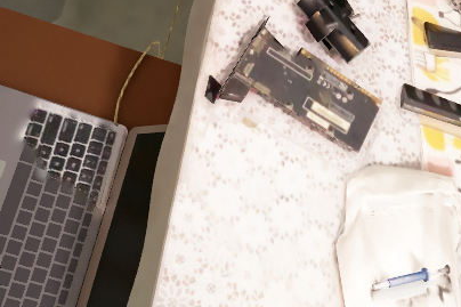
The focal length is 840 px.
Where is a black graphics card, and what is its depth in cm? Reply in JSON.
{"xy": [306, 90], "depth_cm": 86.1}
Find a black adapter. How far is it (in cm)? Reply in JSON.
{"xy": [337, 29], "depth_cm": 88.0}
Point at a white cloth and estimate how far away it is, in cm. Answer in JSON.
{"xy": [379, 221], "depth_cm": 83.4}
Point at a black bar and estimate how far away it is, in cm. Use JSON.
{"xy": [430, 110], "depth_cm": 91.8}
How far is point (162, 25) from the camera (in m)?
1.714
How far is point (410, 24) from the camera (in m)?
0.967
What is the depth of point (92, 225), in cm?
105.4
